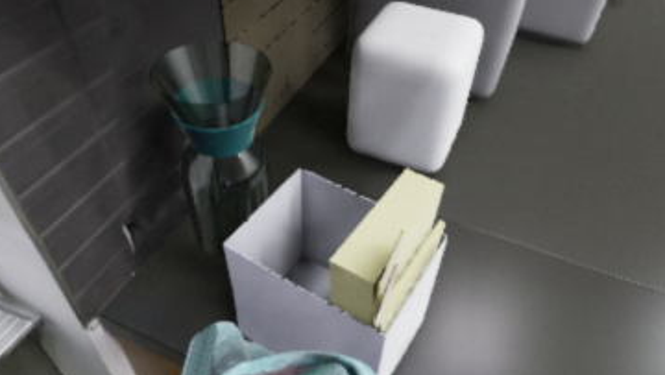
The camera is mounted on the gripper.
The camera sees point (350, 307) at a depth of 15.5in.
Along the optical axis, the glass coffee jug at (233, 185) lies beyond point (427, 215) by 4.7in.
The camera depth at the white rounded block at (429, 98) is 25.1in.
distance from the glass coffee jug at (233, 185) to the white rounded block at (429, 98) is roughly 10.6in
